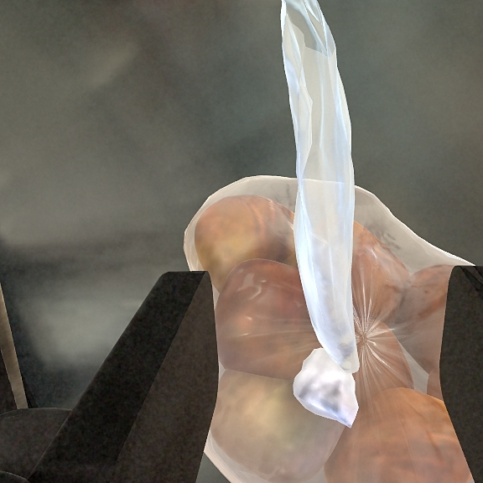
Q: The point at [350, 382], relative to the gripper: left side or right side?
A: right
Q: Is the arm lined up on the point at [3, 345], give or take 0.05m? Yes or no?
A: No
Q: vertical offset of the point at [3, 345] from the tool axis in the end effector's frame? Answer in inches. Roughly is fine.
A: 2 down
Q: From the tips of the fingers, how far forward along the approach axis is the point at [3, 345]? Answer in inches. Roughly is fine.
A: 3
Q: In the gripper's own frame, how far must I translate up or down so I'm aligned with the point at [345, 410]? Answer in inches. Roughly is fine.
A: 3 down
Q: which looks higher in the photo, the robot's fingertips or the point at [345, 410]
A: The robot's fingertips
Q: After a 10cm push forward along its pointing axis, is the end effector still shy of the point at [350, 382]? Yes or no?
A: No
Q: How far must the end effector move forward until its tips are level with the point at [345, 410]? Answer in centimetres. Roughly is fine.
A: 7
